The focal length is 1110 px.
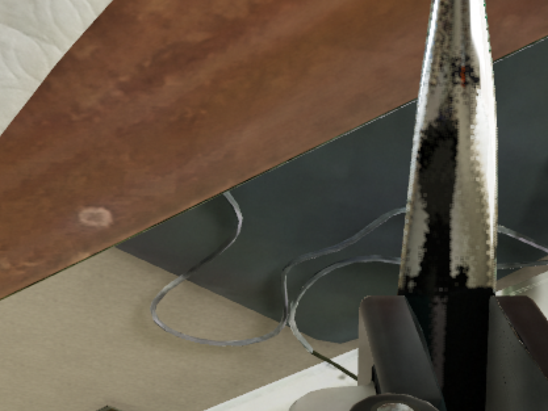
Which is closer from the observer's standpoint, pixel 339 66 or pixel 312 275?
pixel 339 66

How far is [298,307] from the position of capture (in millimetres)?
2155

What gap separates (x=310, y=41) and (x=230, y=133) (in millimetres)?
60

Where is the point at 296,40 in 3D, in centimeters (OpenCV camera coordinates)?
(0.8, -6.0, 40.3)

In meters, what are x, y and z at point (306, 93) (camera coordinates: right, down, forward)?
(0.013, -0.043, 0.427)

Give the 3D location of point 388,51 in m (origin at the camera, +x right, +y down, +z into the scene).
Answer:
(0.042, -0.057, 0.410)

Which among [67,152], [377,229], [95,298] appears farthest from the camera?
[95,298]

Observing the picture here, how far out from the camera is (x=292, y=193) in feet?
6.034

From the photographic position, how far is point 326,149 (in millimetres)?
1743

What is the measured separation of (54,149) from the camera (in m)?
0.449

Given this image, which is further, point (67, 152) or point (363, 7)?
point (67, 152)

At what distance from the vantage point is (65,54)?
0.404 meters

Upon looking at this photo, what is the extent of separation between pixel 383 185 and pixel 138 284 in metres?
0.526

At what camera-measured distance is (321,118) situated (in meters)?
0.440

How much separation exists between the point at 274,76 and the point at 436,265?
0.259m

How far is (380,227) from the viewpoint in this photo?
1.933 m

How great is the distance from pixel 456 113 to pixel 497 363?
3.8 cm

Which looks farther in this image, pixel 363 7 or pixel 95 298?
pixel 95 298

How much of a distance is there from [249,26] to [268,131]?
6.1 centimetres

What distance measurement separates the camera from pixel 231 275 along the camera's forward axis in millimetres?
2045

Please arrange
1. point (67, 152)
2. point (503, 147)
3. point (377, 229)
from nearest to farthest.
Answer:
point (67, 152)
point (503, 147)
point (377, 229)

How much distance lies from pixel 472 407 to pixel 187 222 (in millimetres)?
1737

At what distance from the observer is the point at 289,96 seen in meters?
0.428
